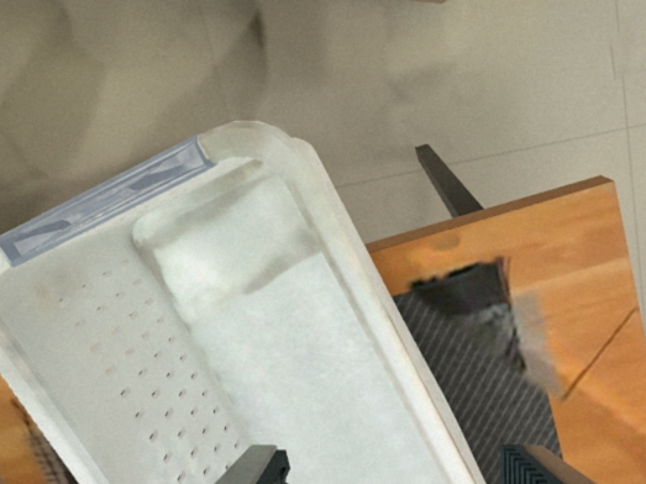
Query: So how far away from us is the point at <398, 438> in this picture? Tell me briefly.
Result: About 364 mm from the camera.
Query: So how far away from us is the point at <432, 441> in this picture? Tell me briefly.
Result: About 228 mm from the camera.
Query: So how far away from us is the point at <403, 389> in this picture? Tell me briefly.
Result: About 224 mm from the camera.
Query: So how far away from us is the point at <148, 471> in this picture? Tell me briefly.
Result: About 271 mm from the camera.
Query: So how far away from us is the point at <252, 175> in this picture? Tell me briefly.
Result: About 332 mm from the camera.
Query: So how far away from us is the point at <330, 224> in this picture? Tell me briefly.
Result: About 211 mm from the camera.
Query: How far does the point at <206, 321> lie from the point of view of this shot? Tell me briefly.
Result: 354 mm, roughly.
